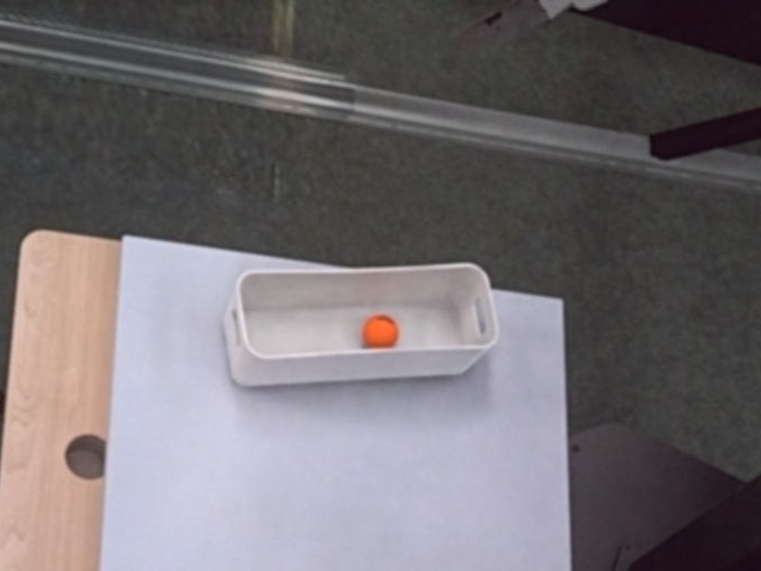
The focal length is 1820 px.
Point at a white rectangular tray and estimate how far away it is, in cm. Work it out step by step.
Pixel: (318, 313)
Endpoints: (225, 329), (495, 314)
Apparent span = sqrt((495 - 225)**2 + (329 - 314)**2) = 270 px
True span ~ 29.1 cm
Depth = focal length * true span / apparent span = 1820 * 29.1 / 270 = 196.2 cm
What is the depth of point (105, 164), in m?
2.741
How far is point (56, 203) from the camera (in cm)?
269.4
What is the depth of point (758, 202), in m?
3.084
